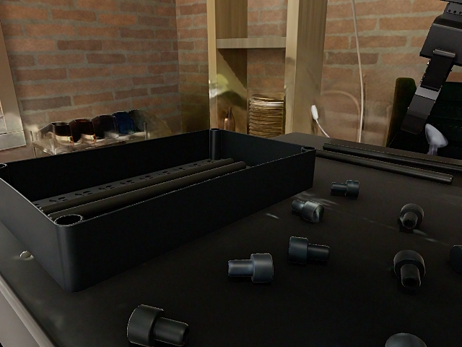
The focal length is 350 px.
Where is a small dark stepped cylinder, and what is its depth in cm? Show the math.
Location: (151, 329)
Edges: (129, 321), (188, 336)
Size in pixels = √((188 − 129)² + (336 − 321)²) = 61 px
Real size ≈ 3.3 cm
Distance from the camera = focal length × real size / size in pixels = 350 × 3.3 / 61 = 18.9 cm
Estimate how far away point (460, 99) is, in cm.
119.8
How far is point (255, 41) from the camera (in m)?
1.52
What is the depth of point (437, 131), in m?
1.19
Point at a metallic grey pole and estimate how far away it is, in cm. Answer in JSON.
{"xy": [375, 165], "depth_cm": 52.5}
